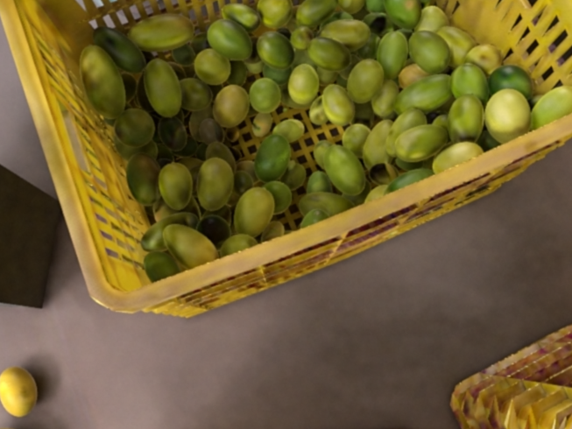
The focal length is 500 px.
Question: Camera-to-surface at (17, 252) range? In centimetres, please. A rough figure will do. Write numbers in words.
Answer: fifty-seven centimetres

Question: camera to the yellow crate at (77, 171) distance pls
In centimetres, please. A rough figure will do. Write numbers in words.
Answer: forty-two centimetres

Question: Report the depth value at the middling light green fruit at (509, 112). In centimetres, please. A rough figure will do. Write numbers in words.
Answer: forty-nine centimetres

